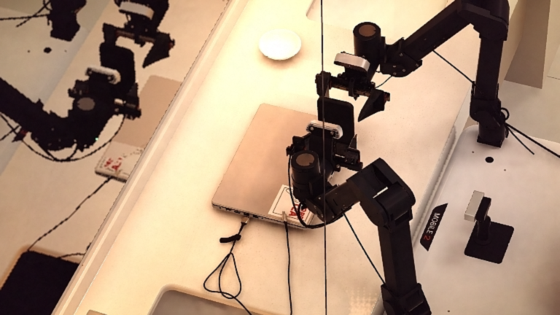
(1) From the small white dish at column 286, row 41, how far is the black charging cable at column 246, row 221? Tell me briefly.
Solution: About 0.57 m, straight-line.
(2) Please tell me the depth of the spot at pixel column 275, row 306 as seen from the camera. Tell me briefly.
Solution: Maybe 4.23 m.
(3) Looking at this photo, what's the depth of the small white dish at column 286, row 41? Tell me briefly.
Solution: Approximately 4.77 m.
(4) How much farther than the spot at pixel column 58, row 15 is the spot at pixel column 135, row 206 from the camera? Tell me briefly.
Solution: Close to 1.04 m.
(5) The spot at pixel column 214, row 176 or the spot at pixel column 71, row 117: which one is nearer the camera? Reply in plain English.
Solution: The spot at pixel column 71, row 117, by the look of it.
